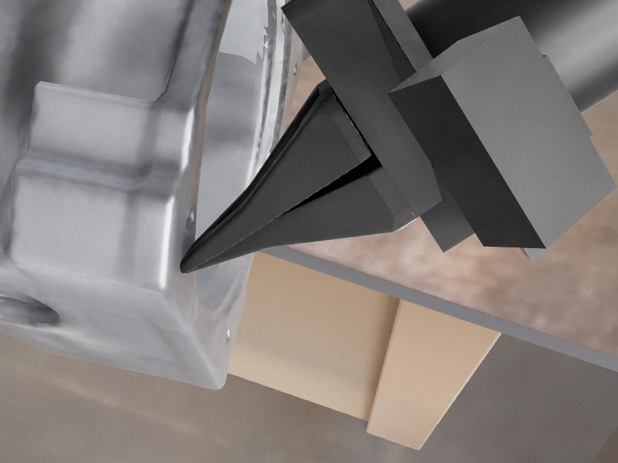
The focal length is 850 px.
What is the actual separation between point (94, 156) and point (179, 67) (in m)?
0.039

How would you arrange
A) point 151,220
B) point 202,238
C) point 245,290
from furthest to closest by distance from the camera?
1. point 245,290
2. point 202,238
3. point 151,220

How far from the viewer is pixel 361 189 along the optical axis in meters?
0.246

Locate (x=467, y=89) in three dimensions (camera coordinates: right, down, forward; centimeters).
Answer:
(3.1, -2.8, 16.8)

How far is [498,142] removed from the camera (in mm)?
171

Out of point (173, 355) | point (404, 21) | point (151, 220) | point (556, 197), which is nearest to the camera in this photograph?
point (556, 197)

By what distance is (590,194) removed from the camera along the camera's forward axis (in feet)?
0.586

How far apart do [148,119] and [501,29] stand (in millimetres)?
128

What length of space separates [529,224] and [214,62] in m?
0.138

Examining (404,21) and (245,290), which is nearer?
(404,21)

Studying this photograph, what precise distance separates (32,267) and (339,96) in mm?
115

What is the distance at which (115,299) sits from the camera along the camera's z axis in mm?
288

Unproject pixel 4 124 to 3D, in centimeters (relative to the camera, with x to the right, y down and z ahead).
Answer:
(-10.9, -3.9, 30.7)

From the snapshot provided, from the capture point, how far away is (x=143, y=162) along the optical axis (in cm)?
26.6

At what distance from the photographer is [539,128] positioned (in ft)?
0.571

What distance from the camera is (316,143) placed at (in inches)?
9.50

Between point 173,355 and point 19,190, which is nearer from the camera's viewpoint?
point 19,190

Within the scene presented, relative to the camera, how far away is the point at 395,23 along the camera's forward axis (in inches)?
9.20

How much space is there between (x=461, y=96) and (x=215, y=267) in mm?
246

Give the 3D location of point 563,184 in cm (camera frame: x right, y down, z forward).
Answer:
(5.3, -1.0, 17.6)

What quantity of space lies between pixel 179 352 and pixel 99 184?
10.6 cm

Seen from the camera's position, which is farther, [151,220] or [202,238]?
[202,238]

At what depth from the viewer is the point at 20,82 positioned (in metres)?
0.301
